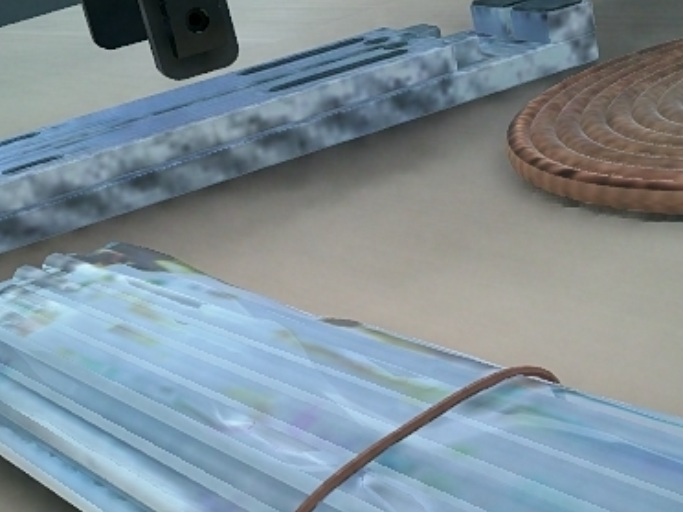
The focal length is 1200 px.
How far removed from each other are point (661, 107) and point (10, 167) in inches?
7.15

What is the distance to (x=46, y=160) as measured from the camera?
34.5cm

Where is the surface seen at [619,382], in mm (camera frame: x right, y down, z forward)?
(45, 20, 191)

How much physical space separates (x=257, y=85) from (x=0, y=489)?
19.9 centimetres

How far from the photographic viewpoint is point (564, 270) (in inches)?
9.38

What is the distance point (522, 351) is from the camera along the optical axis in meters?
0.209

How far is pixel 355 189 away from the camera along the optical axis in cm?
32.1

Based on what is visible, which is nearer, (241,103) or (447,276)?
(447,276)

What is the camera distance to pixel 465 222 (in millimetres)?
278

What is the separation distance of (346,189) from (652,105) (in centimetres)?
8.3

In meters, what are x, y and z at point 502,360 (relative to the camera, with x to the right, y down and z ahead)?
(0.028, 0.018, 0.208)

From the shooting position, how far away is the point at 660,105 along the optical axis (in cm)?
30.8

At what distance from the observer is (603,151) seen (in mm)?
281

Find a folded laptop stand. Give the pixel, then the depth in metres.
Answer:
(393, 77), 0.370 metres

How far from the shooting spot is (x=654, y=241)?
24.2 centimetres

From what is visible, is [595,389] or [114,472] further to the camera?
[595,389]

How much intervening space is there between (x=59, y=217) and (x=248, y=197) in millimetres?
54

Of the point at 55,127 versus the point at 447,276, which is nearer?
the point at 447,276
